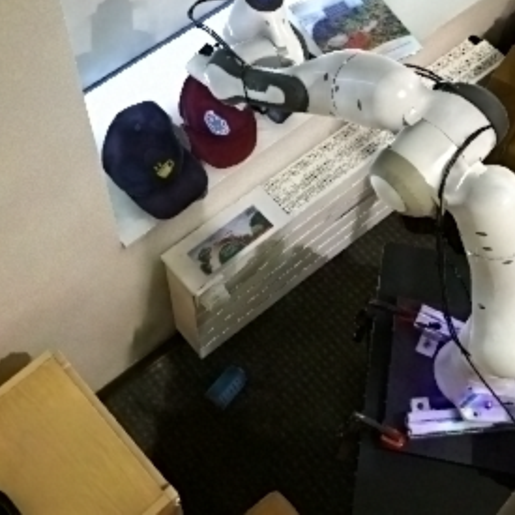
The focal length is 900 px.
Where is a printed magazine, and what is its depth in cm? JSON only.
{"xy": [347, 15], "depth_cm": 223.8}
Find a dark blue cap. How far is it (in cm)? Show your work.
Pixel: (169, 176)
Edges: (116, 114), (182, 211)
Span in pixels = sqrt((182 - 116)^2 + (211 - 114)^2) = 117 px
True span ≈ 26.4 cm
Distance = focal length * true span / span in pixels = 900 * 26.4 / 117 = 203.1 cm
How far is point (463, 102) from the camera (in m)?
1.252
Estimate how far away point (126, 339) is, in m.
2.313
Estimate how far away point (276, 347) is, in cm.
259.1
